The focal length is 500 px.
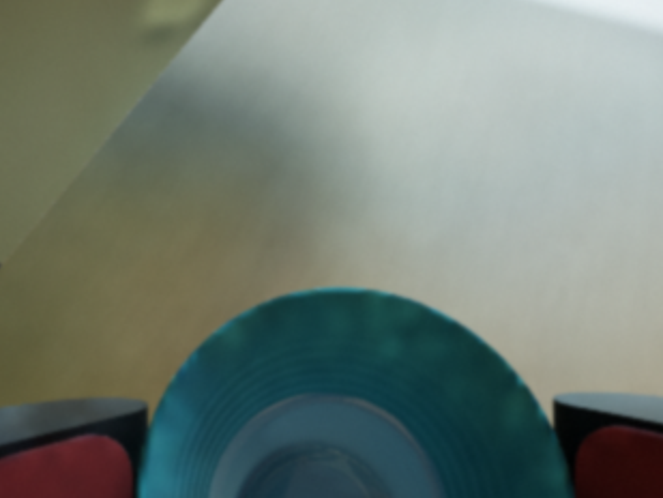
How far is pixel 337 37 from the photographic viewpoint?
0.58 metres

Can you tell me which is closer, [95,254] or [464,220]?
[95,254]

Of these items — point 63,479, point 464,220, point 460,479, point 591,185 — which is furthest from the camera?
point 591,185

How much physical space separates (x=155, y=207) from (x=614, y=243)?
0.39 metres

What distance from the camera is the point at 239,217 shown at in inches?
16.75

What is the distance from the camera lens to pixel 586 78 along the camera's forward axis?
1.809ft

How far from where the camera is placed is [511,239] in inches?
16.76

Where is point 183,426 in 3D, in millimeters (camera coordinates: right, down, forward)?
(-30, 36, 94)

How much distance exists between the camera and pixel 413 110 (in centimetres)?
51.3

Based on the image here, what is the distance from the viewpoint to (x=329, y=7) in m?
0.61

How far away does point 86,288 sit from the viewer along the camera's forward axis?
377 millimetres

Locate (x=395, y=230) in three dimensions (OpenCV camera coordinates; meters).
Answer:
(0.052, -0.013, 0.425)

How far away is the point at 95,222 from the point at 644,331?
0.44 m

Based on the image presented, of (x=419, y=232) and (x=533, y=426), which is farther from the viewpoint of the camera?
(x=419, y=232)

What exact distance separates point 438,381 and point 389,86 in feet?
1.51

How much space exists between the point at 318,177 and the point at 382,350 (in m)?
0.35

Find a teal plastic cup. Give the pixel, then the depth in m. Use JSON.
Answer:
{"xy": [389, 428], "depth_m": 0.132}

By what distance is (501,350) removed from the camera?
0.36m
